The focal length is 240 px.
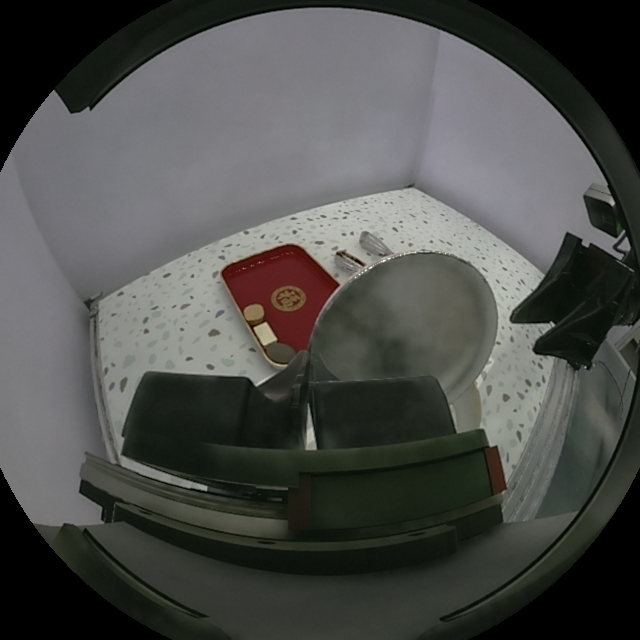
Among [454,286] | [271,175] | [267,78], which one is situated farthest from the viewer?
[271,175]

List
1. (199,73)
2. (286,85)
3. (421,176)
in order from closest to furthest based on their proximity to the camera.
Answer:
(199,73) < (286,85) < (421,176)

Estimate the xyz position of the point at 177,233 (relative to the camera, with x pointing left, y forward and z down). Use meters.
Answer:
(0.315, 0.450, -0.191)

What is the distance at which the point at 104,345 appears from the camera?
30.6 cm

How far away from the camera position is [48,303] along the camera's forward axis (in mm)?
222

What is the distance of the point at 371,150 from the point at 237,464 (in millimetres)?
824

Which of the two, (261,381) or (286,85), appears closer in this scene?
(261,381)

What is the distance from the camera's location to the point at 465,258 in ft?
1.740

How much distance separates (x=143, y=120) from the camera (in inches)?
9.49

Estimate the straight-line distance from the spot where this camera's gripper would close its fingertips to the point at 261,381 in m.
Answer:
0.184

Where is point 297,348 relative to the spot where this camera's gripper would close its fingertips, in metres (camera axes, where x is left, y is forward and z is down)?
(0.024, 0.190, 0.022)

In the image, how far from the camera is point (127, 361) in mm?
296

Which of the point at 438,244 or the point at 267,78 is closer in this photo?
the point at 267,78

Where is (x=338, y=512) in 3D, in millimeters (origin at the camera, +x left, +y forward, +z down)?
(-2, 23, 24)

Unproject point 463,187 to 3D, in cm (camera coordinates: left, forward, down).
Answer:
(-52.1, 68.3, -48.1)

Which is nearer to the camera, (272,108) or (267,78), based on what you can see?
(267,78)

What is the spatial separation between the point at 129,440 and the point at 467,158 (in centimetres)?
98.7

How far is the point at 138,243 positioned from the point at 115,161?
0.187 m

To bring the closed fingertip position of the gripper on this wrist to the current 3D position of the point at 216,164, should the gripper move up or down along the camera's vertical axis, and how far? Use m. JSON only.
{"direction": "up", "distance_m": 0.342}

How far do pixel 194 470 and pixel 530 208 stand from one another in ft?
3.084

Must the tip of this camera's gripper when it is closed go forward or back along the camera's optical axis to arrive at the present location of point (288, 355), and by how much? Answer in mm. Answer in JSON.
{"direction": "forward", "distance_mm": 168}

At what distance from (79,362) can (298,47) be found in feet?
2.498

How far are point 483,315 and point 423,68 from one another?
3.004 feet

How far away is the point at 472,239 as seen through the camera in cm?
60.7

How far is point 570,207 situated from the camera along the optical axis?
0.396 meters

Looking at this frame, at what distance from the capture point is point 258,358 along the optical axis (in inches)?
12.77

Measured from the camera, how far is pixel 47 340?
0.198 m
